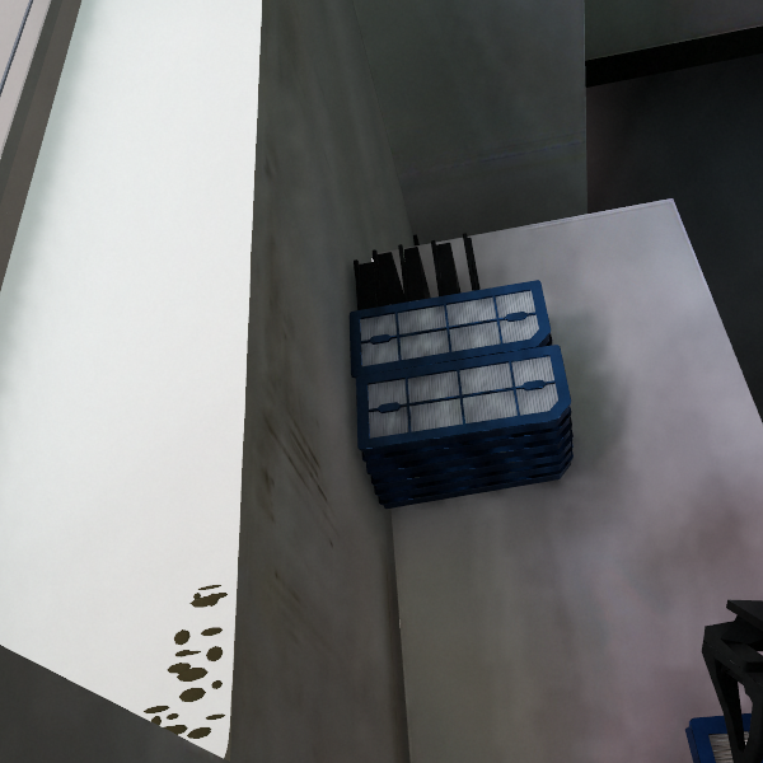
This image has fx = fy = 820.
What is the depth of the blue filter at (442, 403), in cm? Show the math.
Physical span ≈ 20.6 cm
Opposite edges: (357, 417), (568, 384)
Span in the image = √((568 − 357)² + (417 − 384)²) = 214 px
Depth = focal length × physical span / span in the image = 820 × 20.6 / 214 = 78.9 cm
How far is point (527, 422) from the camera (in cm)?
77.1
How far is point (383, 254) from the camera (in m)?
0.96
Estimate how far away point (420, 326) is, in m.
0.86
